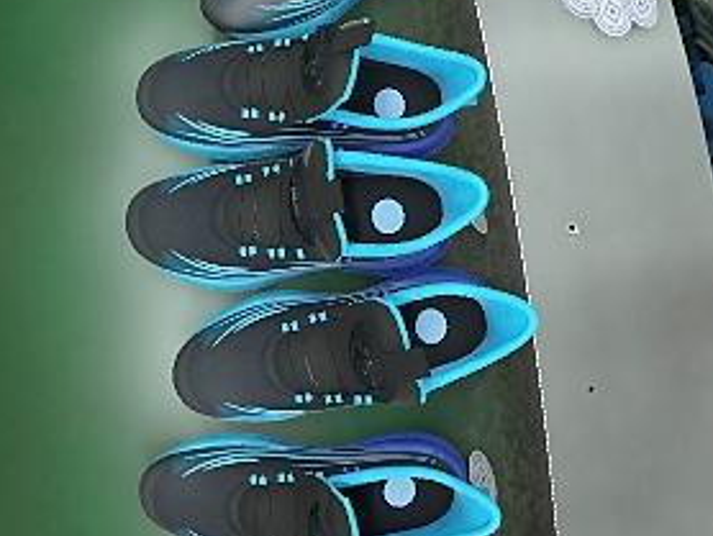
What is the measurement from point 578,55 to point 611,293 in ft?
0.77

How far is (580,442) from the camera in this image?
552 mm

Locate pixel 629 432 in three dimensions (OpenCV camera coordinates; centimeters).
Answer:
(25.9, 16.2, 56.0)

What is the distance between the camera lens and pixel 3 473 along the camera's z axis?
48.1 centimetres

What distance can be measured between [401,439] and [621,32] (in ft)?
1.47

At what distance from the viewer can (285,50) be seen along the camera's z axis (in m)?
0.46

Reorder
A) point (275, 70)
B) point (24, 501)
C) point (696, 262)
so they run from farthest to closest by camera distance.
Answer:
1. point (696, 262)
2. point (24, 501)
3. point (275, 70)

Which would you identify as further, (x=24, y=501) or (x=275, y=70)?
(x=24, y=501)

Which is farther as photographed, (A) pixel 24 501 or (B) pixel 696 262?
(B) pixel 696 262

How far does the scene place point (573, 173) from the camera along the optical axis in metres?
0.56

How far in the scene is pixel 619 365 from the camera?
56.1 centimetres

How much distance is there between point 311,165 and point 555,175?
0.884 feet

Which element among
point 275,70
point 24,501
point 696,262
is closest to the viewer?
point 275,70

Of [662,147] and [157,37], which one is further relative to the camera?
[662,147]

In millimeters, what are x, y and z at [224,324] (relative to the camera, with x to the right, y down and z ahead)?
(-100, 43, 474)

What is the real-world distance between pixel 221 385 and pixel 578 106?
408mm

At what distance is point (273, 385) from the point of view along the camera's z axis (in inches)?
17.93

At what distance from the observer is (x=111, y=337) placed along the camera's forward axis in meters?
0.50

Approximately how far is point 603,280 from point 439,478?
250 millimetres

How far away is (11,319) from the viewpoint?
489mm

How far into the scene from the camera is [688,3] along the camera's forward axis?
921 millimetres

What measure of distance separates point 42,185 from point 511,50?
1.453 feet

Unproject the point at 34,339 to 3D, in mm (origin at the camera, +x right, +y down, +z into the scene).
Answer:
(-272, 65, 491)
